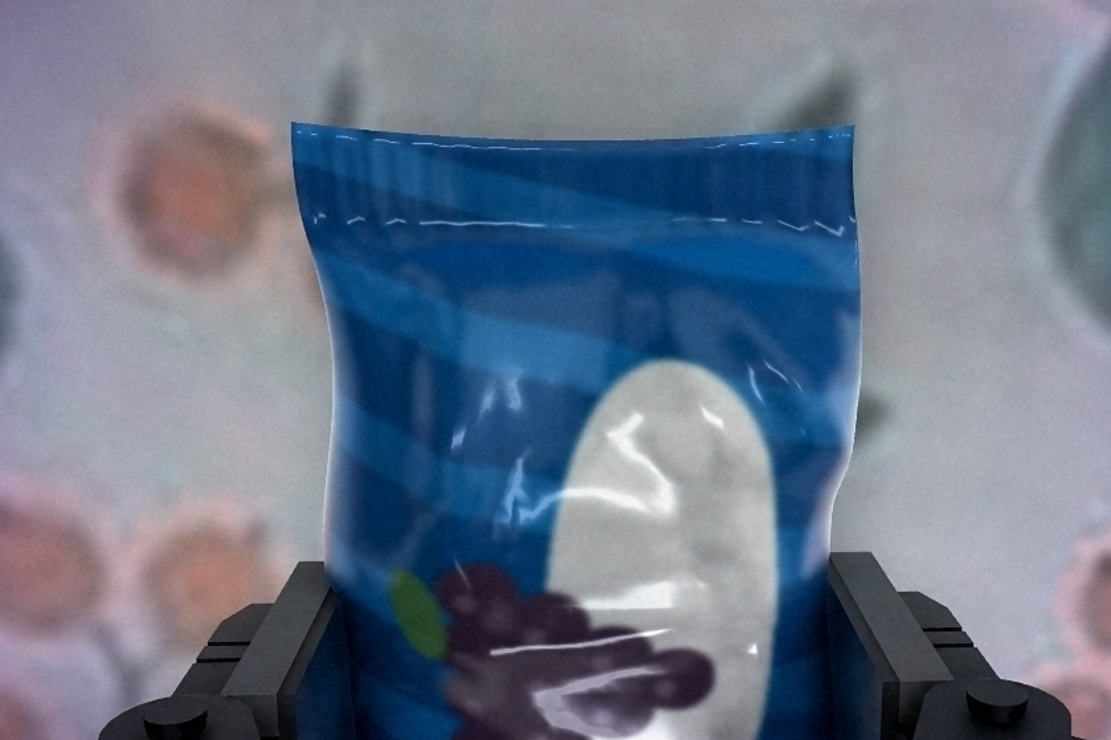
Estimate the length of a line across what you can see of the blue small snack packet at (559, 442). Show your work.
Physical size ≈ 5.4 cm
Edge pixels: (330, 442), (854, 442)
Apparent size = 854 - 330 = 524 px
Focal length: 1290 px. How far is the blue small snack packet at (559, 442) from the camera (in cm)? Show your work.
Depth = focal length · physical size / apparent size = 1290 · 5.4 / 524 = 13.3 cm
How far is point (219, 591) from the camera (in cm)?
20.4
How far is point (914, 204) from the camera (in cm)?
19.2
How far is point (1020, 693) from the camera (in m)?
0.108
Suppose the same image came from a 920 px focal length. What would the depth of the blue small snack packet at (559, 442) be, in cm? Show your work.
Depth = focal length · physical size / apparent size = 920 · 5.4 / 524 = 9.5 cm
